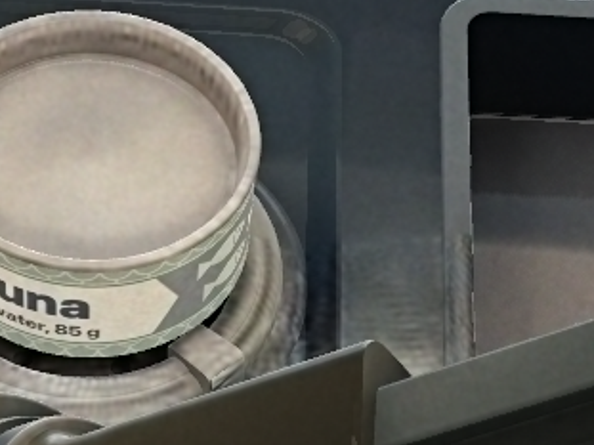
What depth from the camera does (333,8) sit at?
60.1 centimetres

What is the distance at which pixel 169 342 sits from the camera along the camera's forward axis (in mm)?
537

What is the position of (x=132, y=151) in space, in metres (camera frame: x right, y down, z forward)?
(-0.033, -0.014, 0.531)

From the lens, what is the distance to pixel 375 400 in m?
0.217

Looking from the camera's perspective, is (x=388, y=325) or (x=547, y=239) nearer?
(x=388, y=325)

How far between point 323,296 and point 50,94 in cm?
7.0

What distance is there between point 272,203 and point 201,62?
0.136 feet

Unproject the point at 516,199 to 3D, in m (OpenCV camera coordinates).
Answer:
(0.050, -0.005, 0.607)

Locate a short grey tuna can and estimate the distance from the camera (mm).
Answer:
[96,186], 525 mm

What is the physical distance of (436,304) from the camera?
0.547 m

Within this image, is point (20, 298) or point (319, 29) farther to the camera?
point (319, 29)

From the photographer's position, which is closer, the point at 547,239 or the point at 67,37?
the point at 67,37

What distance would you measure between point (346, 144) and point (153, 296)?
0.258 ft

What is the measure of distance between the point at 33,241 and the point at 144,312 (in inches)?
1.00

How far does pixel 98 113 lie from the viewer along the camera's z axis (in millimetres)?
537

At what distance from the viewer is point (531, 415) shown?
0.208m

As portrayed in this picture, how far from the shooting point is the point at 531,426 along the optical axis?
211 millimetres

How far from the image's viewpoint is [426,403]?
21.3 cm
